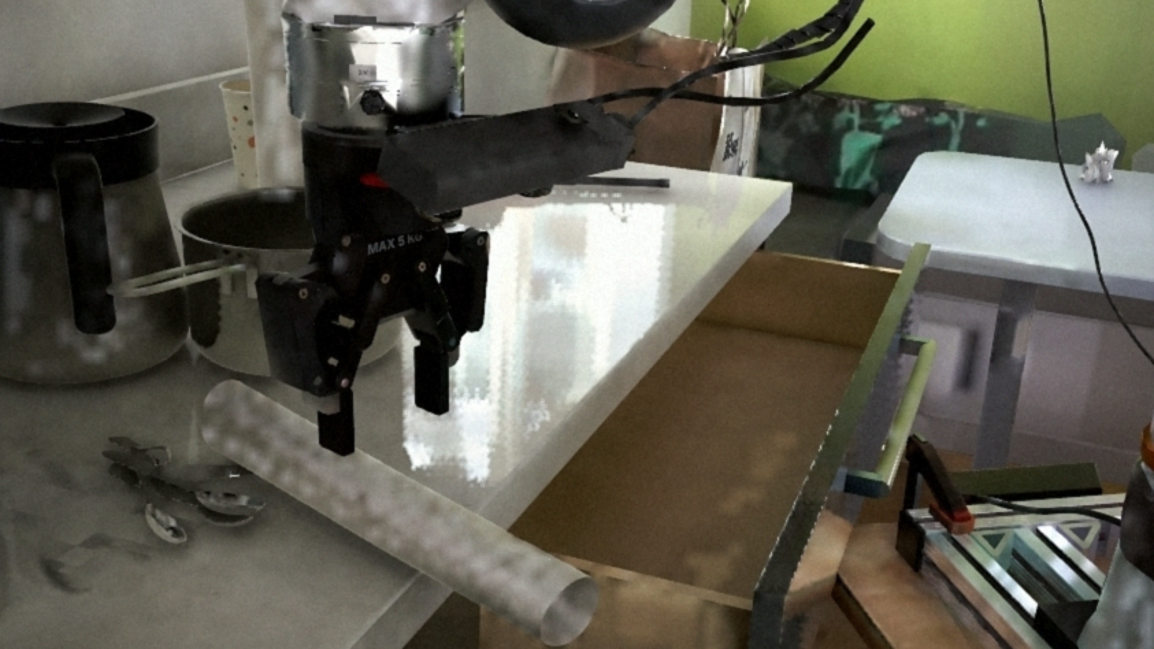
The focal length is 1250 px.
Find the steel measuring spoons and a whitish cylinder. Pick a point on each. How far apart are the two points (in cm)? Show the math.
Steel measuring spoons: at (173, 479), depth ≈ 74.1 cm
Whitish cylinder: at (357, 482), depth ≈ 68.7 cm
Difference in the image plane ≈ 11.9 cm
Depth difference = 74.1 - 68.7 = 5.4 cm
Distance = √(difference in the image plane² + depth difference²) = √(11.9² + 5.4²) = 13.1 cm
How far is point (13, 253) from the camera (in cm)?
84.9
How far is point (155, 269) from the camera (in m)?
0.897
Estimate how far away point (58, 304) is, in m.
0.856
